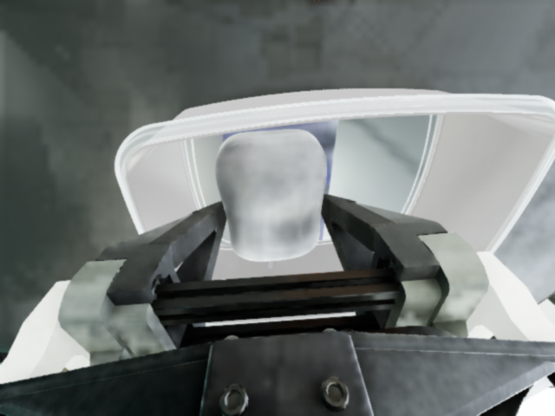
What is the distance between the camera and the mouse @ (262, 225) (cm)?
About 13.1 cm

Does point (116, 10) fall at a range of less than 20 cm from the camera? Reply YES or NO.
YES

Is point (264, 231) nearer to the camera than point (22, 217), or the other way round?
Point (264, 231)

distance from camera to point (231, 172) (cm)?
About 11.9 cm

